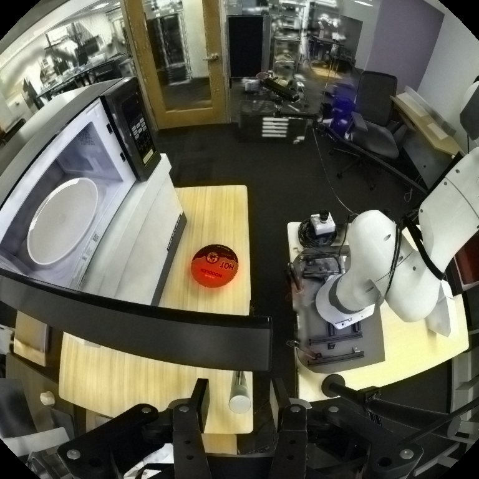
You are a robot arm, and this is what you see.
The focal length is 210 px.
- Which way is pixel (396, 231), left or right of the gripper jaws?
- right
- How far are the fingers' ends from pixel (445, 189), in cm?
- 38.9 cm
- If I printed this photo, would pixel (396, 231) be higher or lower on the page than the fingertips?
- higher
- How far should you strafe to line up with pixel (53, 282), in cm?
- 38.1 cm left
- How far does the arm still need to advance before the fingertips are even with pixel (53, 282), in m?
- 0.185 m
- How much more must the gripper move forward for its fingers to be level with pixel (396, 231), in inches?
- 7.0 in
